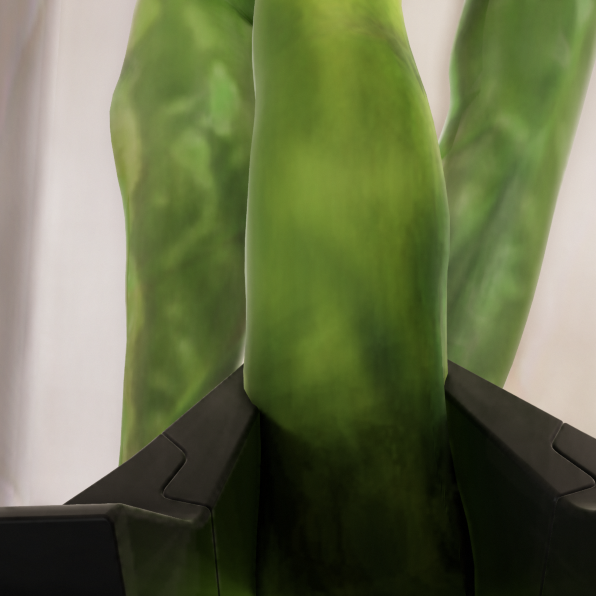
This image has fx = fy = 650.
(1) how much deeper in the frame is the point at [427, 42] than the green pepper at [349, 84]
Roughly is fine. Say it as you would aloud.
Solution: ten centimetres
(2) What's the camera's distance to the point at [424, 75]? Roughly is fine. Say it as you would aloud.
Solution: eighteen centimetres
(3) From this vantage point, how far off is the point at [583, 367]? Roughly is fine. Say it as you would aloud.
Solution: seventeen centimetres
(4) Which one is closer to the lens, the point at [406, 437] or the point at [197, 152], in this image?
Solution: the point at [406, 437]
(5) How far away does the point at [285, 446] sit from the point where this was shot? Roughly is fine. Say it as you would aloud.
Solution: eight centimetres
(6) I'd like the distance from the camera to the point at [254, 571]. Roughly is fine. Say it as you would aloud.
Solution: nine centimetres
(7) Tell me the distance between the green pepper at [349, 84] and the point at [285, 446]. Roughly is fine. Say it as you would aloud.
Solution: five centimetres
